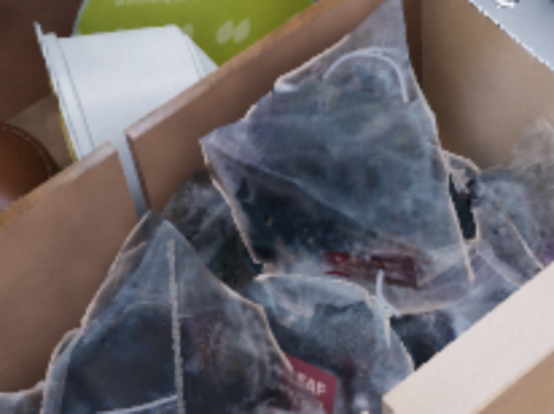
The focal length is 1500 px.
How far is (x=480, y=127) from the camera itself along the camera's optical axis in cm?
30.6

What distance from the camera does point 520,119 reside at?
28.9 centimetres

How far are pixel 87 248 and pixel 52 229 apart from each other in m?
0.012

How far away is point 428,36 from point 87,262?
0.082m

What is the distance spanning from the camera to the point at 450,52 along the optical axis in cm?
29.7

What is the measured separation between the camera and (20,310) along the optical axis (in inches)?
10.82

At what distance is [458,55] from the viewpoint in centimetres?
29.5

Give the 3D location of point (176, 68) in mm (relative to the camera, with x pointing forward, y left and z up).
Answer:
(292, 19, 27)

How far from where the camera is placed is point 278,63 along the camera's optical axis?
0.276 m

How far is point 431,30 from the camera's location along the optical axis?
0.978 ft

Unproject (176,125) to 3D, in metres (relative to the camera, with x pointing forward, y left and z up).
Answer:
(0.268, 0.018, 0.015)

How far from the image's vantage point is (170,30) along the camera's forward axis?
0.987ft

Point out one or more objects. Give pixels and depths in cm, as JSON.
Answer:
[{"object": "pyramid tea bag", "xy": [119, 401], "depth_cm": 24.0}]
